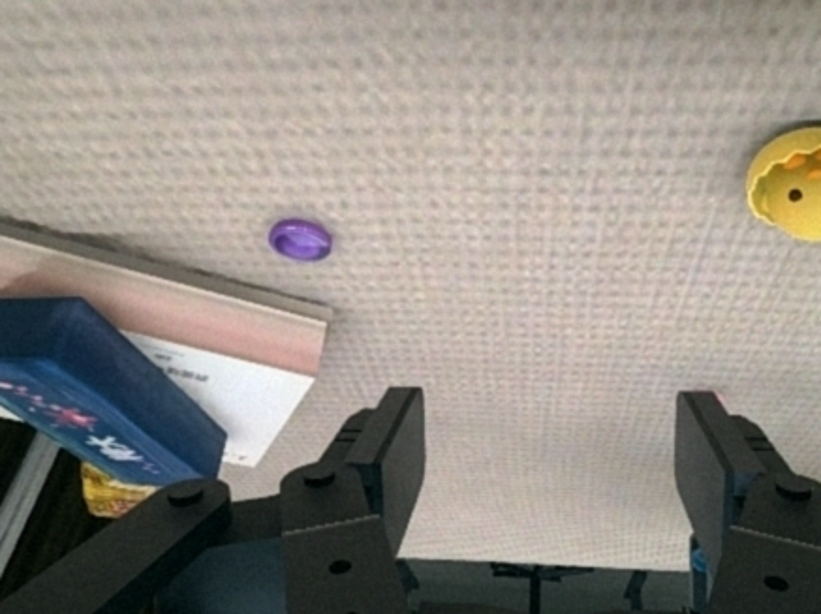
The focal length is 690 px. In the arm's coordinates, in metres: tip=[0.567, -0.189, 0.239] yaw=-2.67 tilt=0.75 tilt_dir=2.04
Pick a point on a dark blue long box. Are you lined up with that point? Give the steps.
Dark blue long box: pixel (19, 348)
Going straight down, the gripper lands at: (547, 24)
Gap right in the picture ≈ -0.224 m
Gap up in the picture ≈ -0.108 m
Picture right, in the arm's axes = (cos(yaw), sin(yaw)) = (cos(-2.67), sin(-2.67)) = (-0.891, -0.454)
Picture up, in the arm's axes = (-sin(yaw), cos(yaw)) = (0.454, -0.891)
Move = gap right × picture right + gap up × picture up = -0.224 × (-0.891, -0.454) + (-0.108) × (0.454, -0.891) = (0.151, 0.198) m
Goal = tip + move = (0.567, -0.189) + (0.151, 0.198) = (0.718, 0.009) m
Distance to move = √(0.151² + 0.198²) = 0.249 m
Lined up (within 0.02 m)? 0.249 ≥ 0.02, so no
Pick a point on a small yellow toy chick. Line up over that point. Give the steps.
Small yellow toy chick: pixel (799, 194)
Going straight down, the gripper lands at: (547, 24)
Gap right in the picture ≈ 0.093 m
Gap up in the picture ≈ -0.056 m
Picture right, in the arm's axes = (cos(yaw), sin(yaw)) = (cos(-2.67), sin(-2.67)) = (-0.891, -0.454)
Picture up, in the arm's axes = (-sin(yaw), cos(yaw)) = (0.454, -0.891)
Move = gap right × picture right + gap up × picture up = 0.093 × (-0.891, -0.454) + (-0.056) × (0.454, -0.891) = (-0.108, 0.008) m
Goal = tip + move = (0.567, -0.189) + (-0.108, 0.008) = (0.459, -0.181) m
Distance to move = √((-0.108)² + 0.008²) = 0.108 m
Already lined up (within 0.02 m)? 0.108 ≥ 0.02, so no
